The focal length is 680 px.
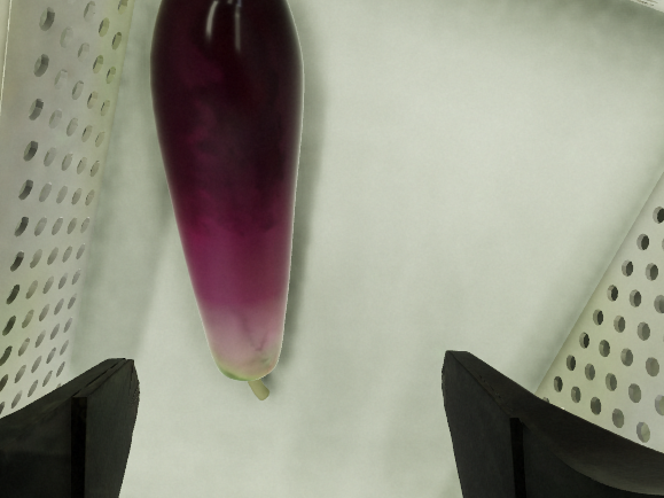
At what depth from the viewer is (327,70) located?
22.3 cm

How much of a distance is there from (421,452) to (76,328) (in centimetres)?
15.6

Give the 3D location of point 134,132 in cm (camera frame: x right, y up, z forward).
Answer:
(-6.8, 4.0, 23.5)

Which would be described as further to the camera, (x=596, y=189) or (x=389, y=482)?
(x=389, y=482)

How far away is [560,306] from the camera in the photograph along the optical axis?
0.867 ft

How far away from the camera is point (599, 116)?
22.8 cm

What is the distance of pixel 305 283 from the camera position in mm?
260

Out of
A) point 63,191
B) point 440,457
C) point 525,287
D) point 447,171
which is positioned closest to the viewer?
point 63,191

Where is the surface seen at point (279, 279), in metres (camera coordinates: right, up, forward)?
(-0.018, -0.010, 0.232)

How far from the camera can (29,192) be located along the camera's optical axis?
0.597 ft

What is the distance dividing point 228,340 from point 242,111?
0.089 m

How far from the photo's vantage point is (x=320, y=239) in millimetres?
251

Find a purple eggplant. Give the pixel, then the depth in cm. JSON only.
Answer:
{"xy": [245, 185], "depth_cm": 20.3}

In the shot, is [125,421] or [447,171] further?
[447,171]

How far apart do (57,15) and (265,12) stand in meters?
0.052

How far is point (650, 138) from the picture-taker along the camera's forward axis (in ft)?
0.758

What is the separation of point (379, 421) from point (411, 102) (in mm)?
140

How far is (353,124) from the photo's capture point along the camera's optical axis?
0.231 m
